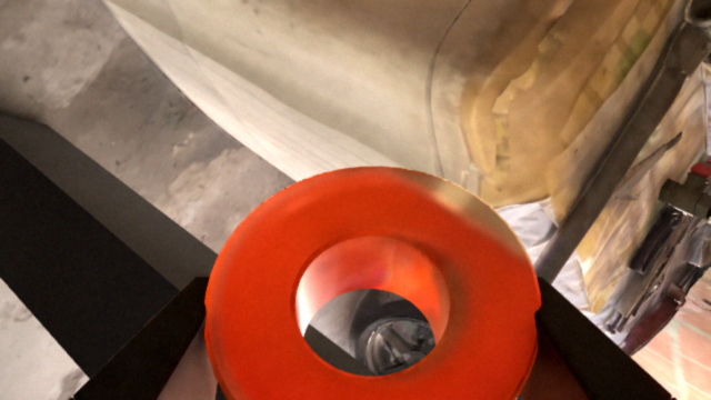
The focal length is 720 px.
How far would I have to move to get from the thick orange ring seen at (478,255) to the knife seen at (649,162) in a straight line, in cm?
64.7 cm
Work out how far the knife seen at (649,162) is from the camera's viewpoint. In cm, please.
70.4 cm
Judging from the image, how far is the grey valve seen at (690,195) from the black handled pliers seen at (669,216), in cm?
5.5 cm
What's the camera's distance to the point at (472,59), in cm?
54.4 cm
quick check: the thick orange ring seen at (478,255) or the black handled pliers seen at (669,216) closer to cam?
the thick orange ring
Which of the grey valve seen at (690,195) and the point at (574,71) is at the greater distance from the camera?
the grey valve seen at (690,195)
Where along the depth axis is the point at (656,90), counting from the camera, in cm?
60.3 cm
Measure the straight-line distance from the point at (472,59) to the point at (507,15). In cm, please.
4.2 cm
